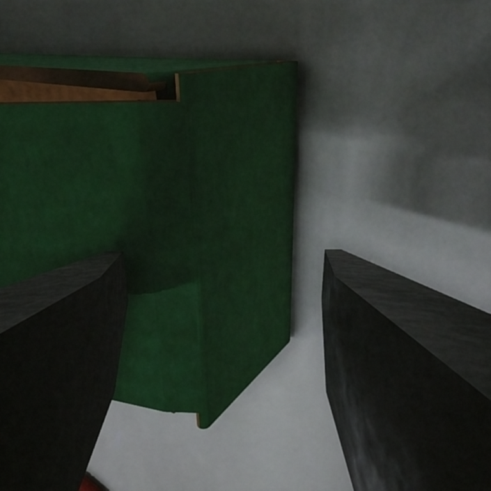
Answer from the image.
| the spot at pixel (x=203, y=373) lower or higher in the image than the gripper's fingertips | lower |
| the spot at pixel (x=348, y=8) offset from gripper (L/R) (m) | right: 0.020 |
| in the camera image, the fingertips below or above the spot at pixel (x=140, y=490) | above |
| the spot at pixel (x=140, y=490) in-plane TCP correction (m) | left: 0.036, down: 0.121 |
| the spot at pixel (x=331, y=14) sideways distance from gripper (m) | right: 0.017 |
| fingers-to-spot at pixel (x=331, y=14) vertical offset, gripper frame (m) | up: 0.037 |
